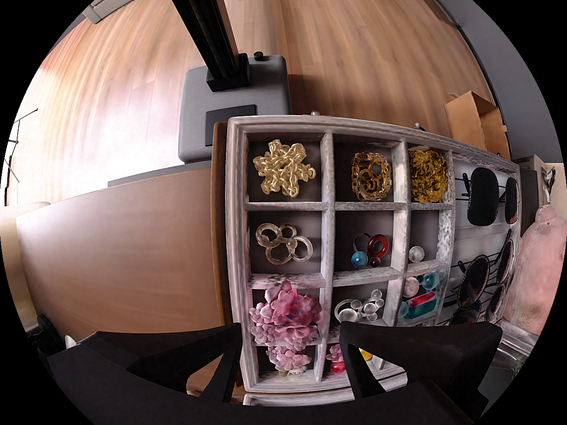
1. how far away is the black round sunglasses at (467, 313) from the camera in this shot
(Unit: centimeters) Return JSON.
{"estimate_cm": 11}
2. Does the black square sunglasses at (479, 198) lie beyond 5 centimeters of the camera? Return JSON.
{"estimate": true}
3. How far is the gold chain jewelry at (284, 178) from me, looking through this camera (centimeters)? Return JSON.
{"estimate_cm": 11}
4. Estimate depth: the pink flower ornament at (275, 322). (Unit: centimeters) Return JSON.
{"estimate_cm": 10}
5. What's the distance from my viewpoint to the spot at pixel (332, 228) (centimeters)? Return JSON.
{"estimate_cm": 11}
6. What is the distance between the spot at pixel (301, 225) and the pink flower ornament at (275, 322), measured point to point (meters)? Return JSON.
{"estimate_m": 0.06}
